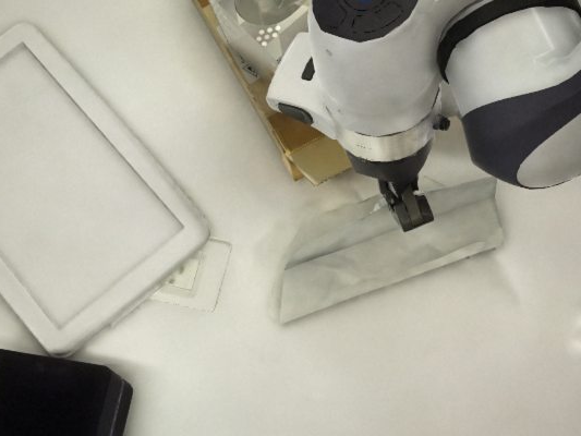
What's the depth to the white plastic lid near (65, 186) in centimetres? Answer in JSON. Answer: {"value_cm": 119.0}
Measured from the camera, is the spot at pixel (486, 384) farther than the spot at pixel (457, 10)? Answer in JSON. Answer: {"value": true}
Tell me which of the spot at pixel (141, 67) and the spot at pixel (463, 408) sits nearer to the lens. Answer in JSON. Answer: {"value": "spot at pixel (463, 408)"}
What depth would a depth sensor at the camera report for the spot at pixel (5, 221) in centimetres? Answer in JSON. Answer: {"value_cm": 118.3}
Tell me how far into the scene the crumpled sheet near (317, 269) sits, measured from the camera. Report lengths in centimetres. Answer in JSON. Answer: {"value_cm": 111.3}
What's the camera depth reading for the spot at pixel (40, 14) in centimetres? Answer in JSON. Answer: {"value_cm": 127.5}
